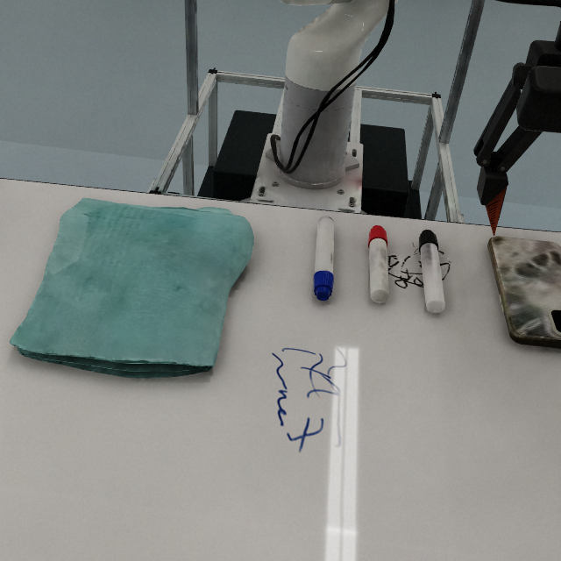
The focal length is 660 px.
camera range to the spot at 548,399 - 577 millimeters
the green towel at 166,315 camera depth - 579 millimeters
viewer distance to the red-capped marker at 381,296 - 651 millimeters
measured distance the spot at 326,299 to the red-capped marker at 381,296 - 55 millimeters
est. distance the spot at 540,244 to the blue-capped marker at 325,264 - 252 millimeters
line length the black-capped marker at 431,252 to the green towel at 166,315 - 288 millimeters
